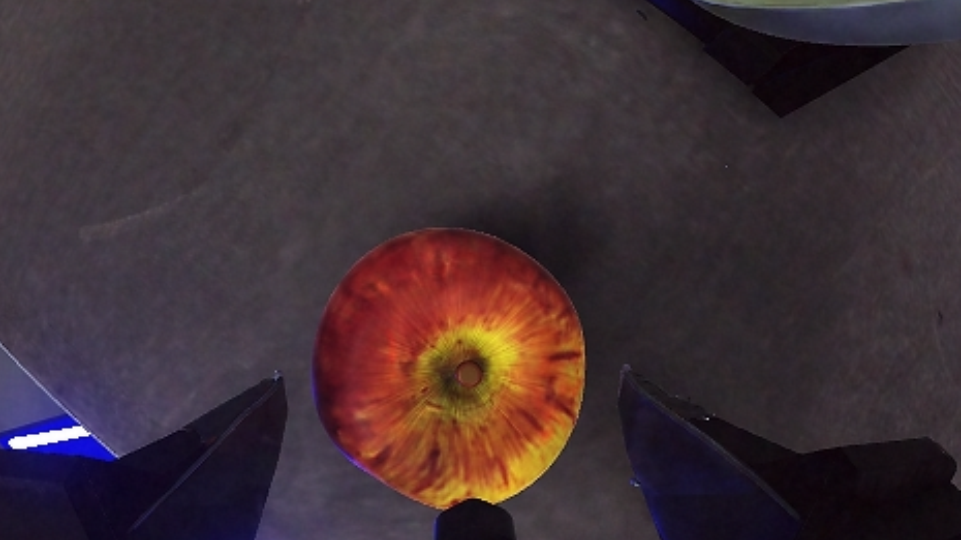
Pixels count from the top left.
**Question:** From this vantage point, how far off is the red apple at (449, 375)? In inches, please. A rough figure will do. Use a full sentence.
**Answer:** The distance between the lens and the red apple at (449, 375) is 5 inches.

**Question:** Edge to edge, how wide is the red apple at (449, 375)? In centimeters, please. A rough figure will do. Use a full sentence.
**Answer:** To fit around the red apple at (449, 375), the fingers should spread 6 centimeters.

